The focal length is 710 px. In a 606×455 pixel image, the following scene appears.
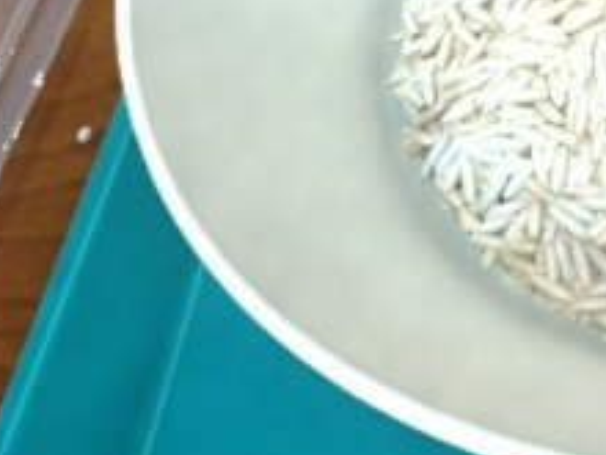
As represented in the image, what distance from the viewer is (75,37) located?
0.17 metres

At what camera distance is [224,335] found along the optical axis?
0.12 metres

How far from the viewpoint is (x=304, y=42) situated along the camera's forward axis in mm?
96

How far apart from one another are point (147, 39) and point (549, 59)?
0.158 ft

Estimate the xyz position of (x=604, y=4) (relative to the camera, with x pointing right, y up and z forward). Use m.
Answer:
(0.039, 0.029, 0.084)

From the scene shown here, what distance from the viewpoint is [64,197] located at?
6.24 inches

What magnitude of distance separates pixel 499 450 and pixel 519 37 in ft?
0.21

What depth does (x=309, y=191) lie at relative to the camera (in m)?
0.08

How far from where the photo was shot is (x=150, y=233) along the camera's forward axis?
0.12 m

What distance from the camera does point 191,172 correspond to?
0.07 m

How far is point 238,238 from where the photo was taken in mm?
64

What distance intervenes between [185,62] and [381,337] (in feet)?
0.12

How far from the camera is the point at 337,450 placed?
103 millimetres

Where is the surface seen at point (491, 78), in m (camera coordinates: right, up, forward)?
(0.025, 0.020, 0.091)

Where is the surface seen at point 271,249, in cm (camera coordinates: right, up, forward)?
(-0.2, -0.2, 6.5)
